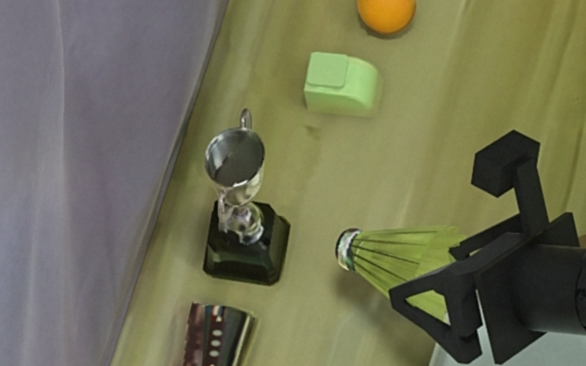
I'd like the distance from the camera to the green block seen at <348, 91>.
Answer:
Around 7.0 ft
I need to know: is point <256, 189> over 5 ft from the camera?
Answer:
Yes
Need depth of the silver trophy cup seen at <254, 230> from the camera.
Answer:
Around 6.7 ft
